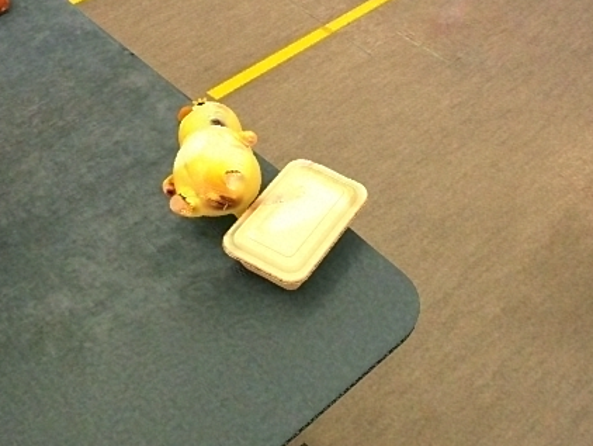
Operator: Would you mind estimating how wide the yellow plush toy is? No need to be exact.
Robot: 12 centimeters.
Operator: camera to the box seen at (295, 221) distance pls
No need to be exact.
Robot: 91 centimeters.
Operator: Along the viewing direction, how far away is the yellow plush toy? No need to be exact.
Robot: 90 centimeters.
